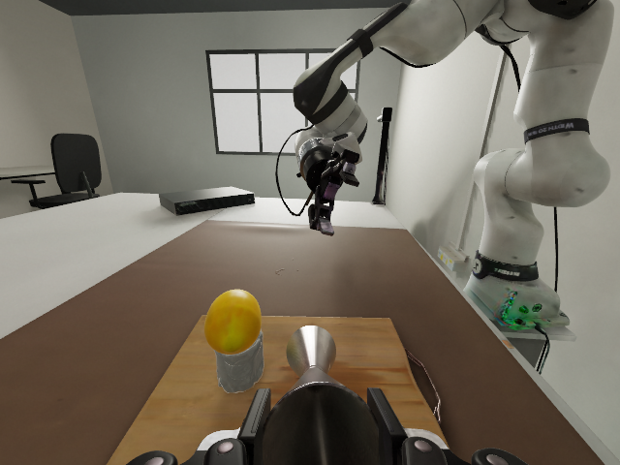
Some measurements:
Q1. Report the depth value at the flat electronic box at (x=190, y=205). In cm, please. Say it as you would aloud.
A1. one hundred nine centimetres

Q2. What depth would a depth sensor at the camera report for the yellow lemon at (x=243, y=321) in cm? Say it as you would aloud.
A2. twenty-seven centimetres

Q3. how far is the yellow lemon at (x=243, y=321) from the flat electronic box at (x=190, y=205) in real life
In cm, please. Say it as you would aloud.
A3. ninety-six centimetres

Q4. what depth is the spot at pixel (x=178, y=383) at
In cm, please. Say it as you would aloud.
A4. thirty-one centimetres

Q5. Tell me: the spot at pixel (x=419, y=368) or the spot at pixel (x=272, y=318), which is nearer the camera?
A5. the spot at pixel (x=419, y=368)

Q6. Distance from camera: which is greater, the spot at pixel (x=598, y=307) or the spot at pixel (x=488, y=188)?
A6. the spot at pixel (x=598, y=307)

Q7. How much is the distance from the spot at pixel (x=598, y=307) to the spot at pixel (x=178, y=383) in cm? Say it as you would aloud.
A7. one hundred twenty-one centimetres

